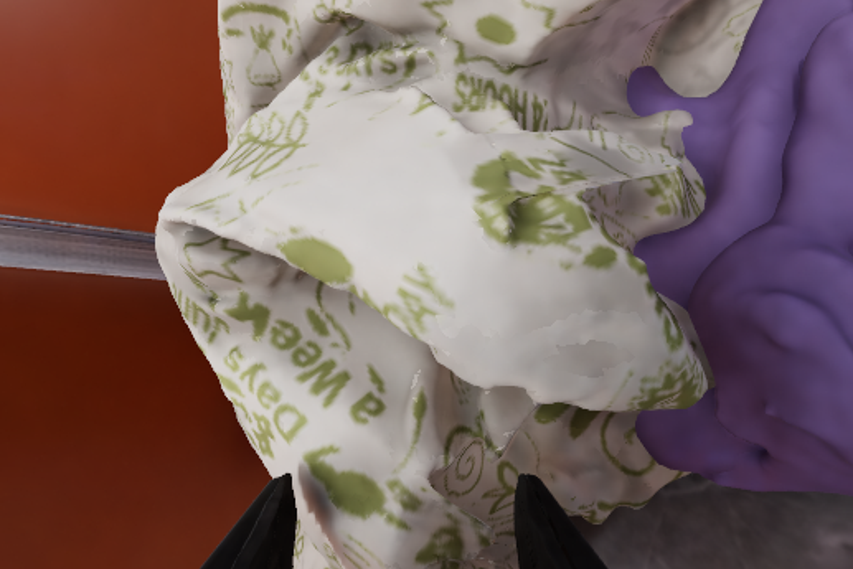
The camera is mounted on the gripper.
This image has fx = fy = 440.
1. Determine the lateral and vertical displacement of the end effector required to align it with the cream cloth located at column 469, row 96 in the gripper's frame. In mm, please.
right 15, then up 78
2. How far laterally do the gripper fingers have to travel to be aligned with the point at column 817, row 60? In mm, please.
right 103
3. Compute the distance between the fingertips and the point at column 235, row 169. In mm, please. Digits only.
78
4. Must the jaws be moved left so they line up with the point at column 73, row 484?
yes
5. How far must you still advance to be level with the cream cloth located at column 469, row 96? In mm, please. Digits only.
39
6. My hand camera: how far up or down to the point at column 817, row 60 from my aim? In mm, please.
up 85
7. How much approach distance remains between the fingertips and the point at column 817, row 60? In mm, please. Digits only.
54
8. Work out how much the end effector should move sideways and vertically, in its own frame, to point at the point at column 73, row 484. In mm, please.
left 239, then down 201
